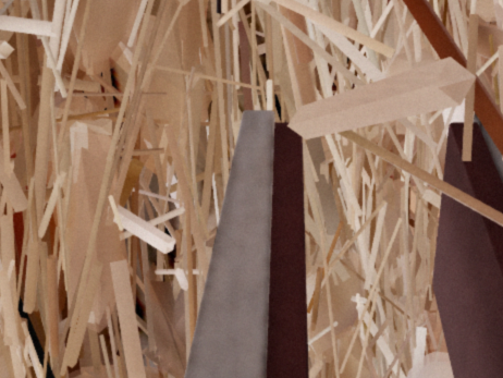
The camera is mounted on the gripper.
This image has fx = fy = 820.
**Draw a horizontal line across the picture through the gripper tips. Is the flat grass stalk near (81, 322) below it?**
Yes.

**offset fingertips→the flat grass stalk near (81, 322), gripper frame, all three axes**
The move is 4.7 cm left, 4.8 cm down and 3.2 cm forward.

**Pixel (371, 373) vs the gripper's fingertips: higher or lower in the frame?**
Pixel (371, 373) is lower in the frame.

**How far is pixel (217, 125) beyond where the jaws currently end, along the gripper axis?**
Estimated 5.0 cm.

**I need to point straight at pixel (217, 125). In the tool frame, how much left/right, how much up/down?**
The in-plane displacement from the gripper axis to pixel (217, 125) amounts to 2.2 cm left and 1.7 cm down.

